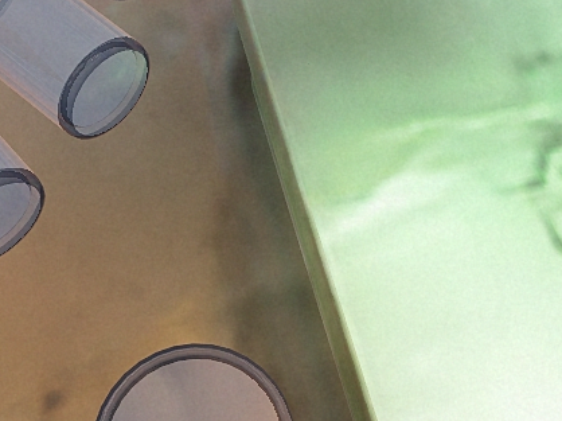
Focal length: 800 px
Question: At what distance from the camera does the spot at column 308, row 203 appear?
Answer: 15.2 cm.

Question: Estimate how far the spot at column 514, row 137 lies from the clear tube located at column 188, row 413 in the physical scene.
Answer: 8.3 cm.

Question: How far is the spot at column 526, row 205 to the spot at column 374, row 149?
Answer: 3.1 cm.

